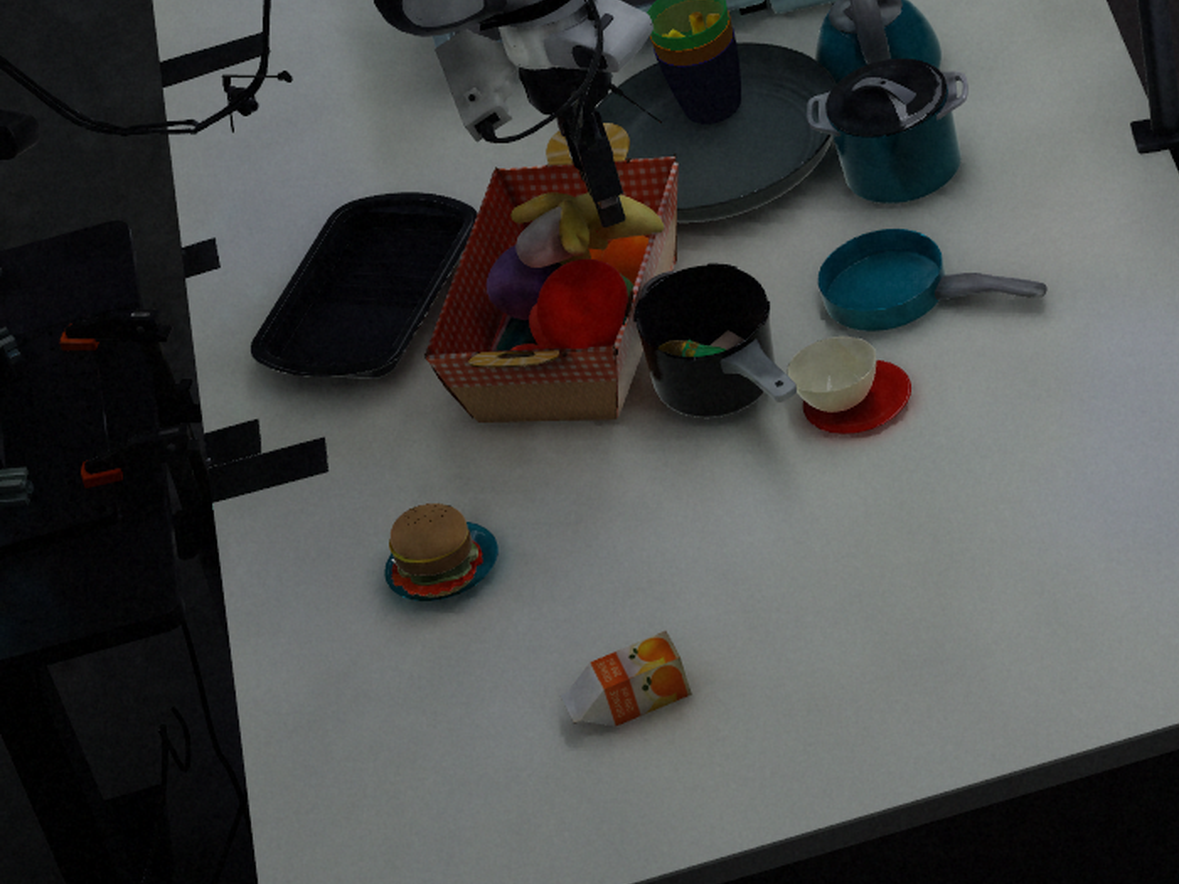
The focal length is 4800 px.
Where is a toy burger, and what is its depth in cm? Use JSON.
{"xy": [418, 554], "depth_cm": 404.6}
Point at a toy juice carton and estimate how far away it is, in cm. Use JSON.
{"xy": [618, 687], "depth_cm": 389.4}
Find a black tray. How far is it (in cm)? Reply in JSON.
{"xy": [388, 282], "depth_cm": 445.5}
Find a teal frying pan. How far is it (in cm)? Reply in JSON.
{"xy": [888, 292], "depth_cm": 429.2}
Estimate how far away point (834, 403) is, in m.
4.140
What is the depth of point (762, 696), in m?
3.907
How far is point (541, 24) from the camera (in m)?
4.077
